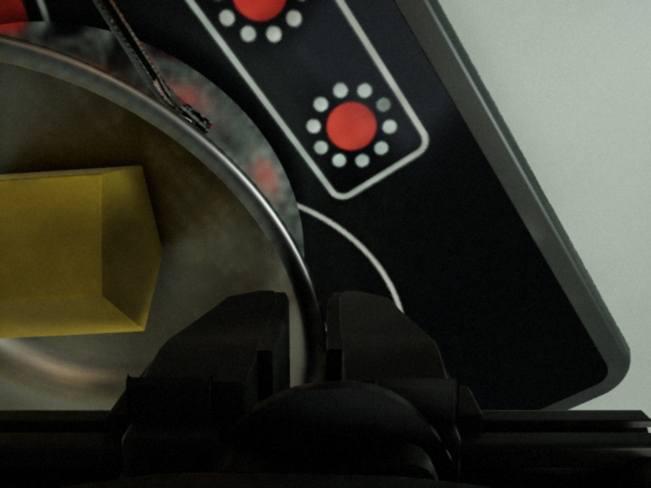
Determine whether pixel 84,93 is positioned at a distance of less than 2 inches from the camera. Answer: No.
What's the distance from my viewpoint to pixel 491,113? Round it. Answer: 6 inches.
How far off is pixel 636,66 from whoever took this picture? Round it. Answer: 6 inches.
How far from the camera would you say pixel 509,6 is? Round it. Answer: 5 inches.
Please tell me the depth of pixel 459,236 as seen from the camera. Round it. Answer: 6 inches.
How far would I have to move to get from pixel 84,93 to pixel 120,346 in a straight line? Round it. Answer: 3 inches.
